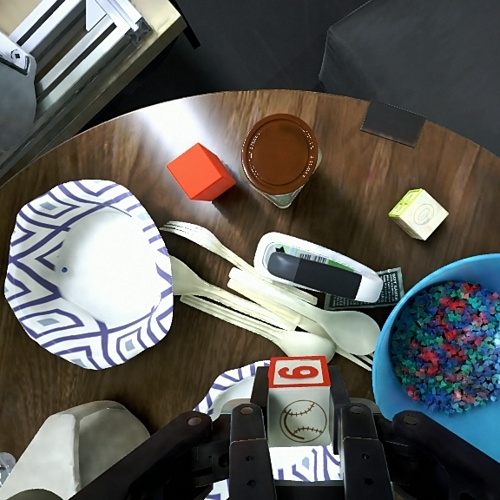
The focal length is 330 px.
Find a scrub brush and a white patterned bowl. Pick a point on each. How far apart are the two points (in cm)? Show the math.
Scrub brush: at (345, 277), depth ≈ 23.4 cm
White patterned bowl: at (123, 299), depth ≈ 29.5 cm
Offset in the image plane ≈ 18.9 cm
Depth offset = 29.5 - 23.4 = 6.1 cm
Straight-line distance = √(offset in the image plane² + depth offset²) = √(18.9² + 6.1²) = 19.9 cm
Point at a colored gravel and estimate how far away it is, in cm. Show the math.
Position in the image: (474, 337)
Opposite edges: (435, 285), (478, 404)
Size in the image = √((478 - 435)² + (404 - 285)²) = 127 px
True size ≈ 11.7 cm
Depth = focal length × true size / size in the image = 330 × 11.7 / 127 = 30.4 cm
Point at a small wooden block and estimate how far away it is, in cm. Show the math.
Position in the image: (303, 383)
Opposite edges: (269, 401), (328, 401)
Size in the image = 328 - 269 = 59 px
True size ≈ 2.7 cm
Depth = focal length × true size / size in the image = 330 × 2.7 / 59 = 15.1 cm
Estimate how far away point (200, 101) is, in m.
0.283
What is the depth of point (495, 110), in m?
0.911
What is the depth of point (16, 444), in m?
0.321
